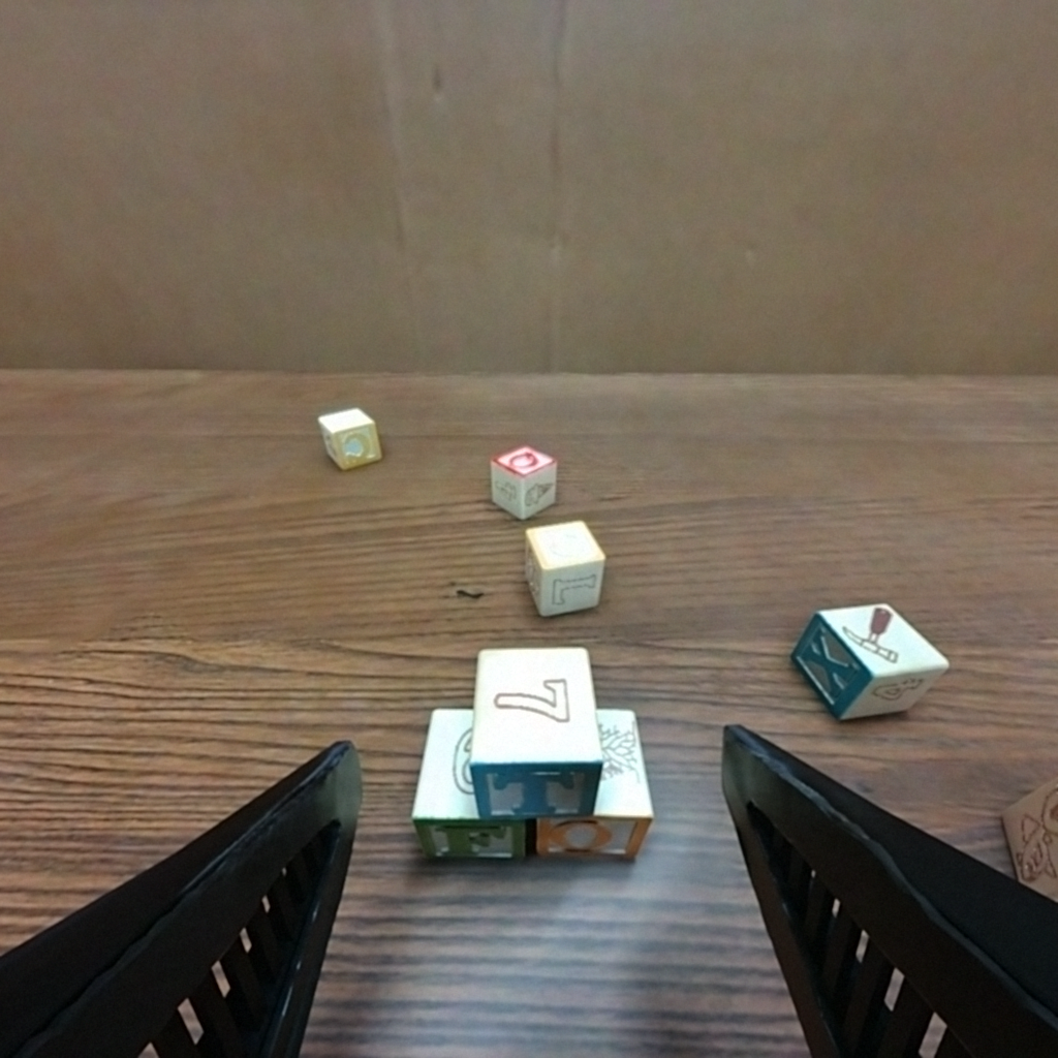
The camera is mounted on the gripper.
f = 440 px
- What width must the gripper clear to close on the red topped block seen at (x=527, y=468), in mm? Number only.
= 39
- So which is further, the red topped block seen at (x=527, y=468) or the yellow topped block seen at (x=572, y=579)?
= red topped block
